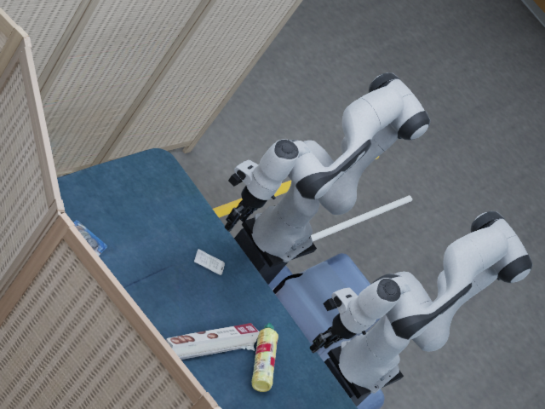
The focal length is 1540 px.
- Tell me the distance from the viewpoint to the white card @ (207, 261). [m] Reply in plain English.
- The camera is 4.73 meters from the white card @ (207, 261).
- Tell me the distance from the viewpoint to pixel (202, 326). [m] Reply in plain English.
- The camera is 4.57 meters from pixel (202, 326).
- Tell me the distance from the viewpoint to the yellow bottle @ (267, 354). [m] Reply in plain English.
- The camera is 4.55 meters from the yellow bottle @ (267, 354).
